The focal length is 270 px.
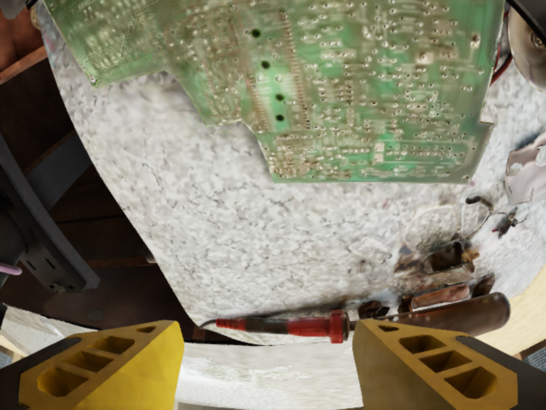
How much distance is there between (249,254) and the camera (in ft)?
0.64

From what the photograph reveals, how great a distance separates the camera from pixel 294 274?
0.21m

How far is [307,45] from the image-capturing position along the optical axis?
0.09 metres

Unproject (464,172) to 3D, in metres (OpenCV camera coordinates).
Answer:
(0.101, -0.017, 0.118)

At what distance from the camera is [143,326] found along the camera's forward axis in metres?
0.07

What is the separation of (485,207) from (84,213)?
0.87m

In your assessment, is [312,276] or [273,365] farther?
[273,365]

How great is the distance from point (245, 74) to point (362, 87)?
0.05m

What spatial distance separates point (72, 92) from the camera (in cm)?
11.9

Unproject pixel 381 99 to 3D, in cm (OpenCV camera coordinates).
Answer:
(4.4, -4.2, 9.8)

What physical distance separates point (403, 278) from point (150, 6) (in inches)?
10.08

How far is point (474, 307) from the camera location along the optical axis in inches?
8.17

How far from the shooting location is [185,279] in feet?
0.71

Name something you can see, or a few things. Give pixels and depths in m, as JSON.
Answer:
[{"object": "red handled soldering iron", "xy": [301, 325], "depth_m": 0.229}, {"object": "grey brown rectangular component", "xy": [445, 257], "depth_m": 0.186}, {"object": "reddish-brown rounded bar", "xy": [453, 293], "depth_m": 0.218}, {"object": "dark curved strip", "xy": [481, 199], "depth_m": 0.158}, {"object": "crumpled scrap", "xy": [528, 190], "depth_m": 0.149}]

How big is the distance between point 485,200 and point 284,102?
0.542 feet

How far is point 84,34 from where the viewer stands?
0.09m

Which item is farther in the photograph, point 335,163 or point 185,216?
point 185,216

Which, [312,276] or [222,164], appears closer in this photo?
[222,164]
